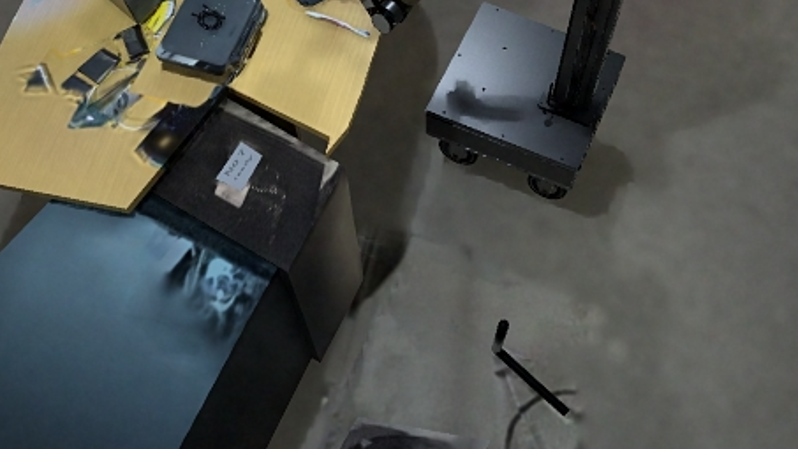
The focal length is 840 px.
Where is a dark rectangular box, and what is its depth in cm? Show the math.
Pixel: (314, 256)
Edge pixels: (250, 251), (339, 164)
Apparent size = √((339 − 250)² + (251 − 164)²) = 124 px
True size ≈ 33.4 cm
Depth = focal length × true size / apparent size = 840 × 33.4 / 124 = 226.3 cm
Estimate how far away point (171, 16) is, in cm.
231.8
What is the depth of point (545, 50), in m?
2.879
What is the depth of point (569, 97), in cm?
275.1
